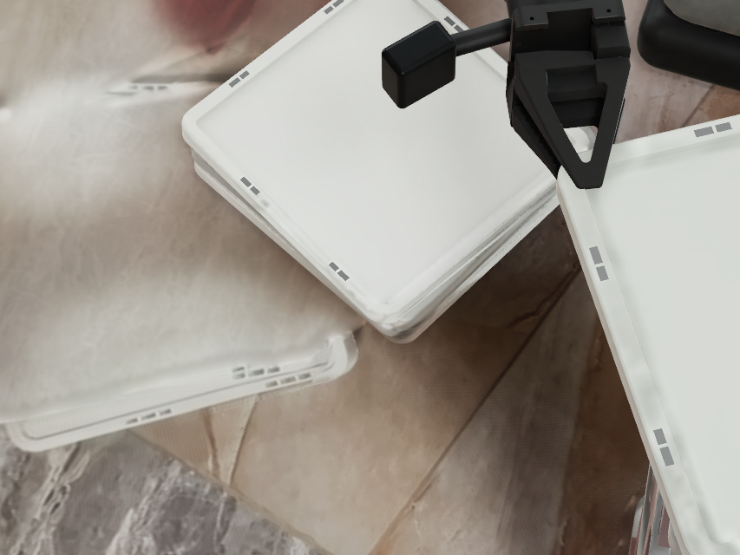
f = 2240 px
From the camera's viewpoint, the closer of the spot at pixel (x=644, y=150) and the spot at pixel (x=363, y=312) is the spot at pixel (x=644, y=150).
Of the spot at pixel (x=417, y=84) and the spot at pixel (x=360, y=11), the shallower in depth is the spot at pixel (x=417, y=84).
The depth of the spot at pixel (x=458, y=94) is 2.03 meters.
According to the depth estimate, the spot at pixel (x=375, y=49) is 2.06 meters from the camera.
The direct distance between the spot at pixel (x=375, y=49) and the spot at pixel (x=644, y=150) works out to 0.78 meters.
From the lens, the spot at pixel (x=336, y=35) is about 2.06 meters away.
